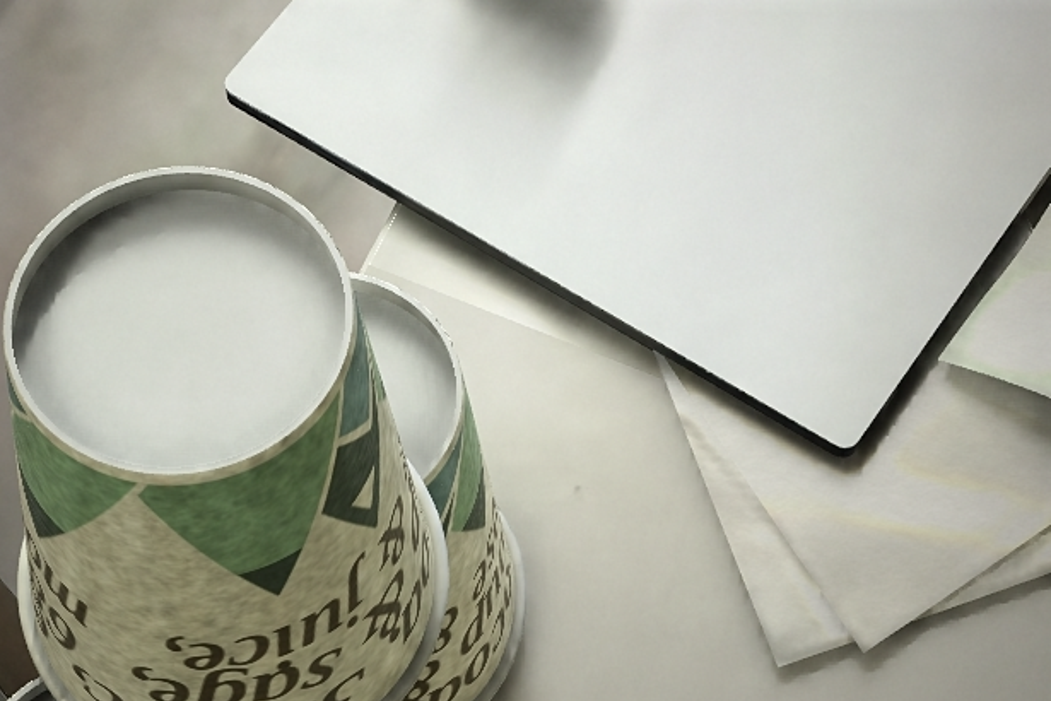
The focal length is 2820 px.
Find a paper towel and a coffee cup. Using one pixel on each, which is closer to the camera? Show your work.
Paper towel: at (768, 551), depth: about 70.8 cm
Coffee cup: at (252, 394), depth: about 48.7 cm
Depths: 48.7 < 70.8
Answer: coffee cup
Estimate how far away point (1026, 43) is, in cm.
76.9
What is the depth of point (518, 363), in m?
0.738
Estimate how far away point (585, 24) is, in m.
0.777
